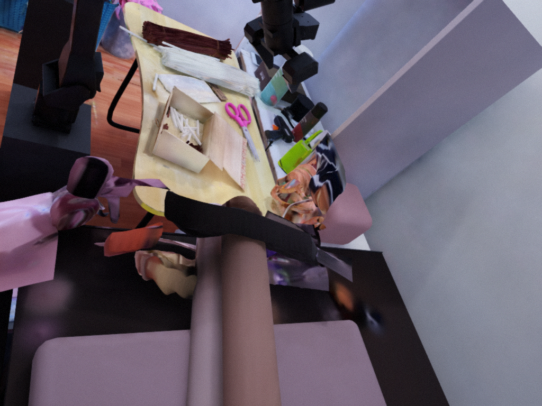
The pink ribbon seen at (113, 190) is how far from the camera, in cm?
=> 56.6 cm
So how far is the small cardboard box seen at (214, 134) from the pink ribbon seen at (113, 190), in cm?
=> 38.7 cm
In this picture, how far from the camera is the small cardboard box seen at (214, 134), in cm?
=> 90.9 cm
The spot at pixel (133, 330) is how far from the camera, in cm?
=> 56.6 cm
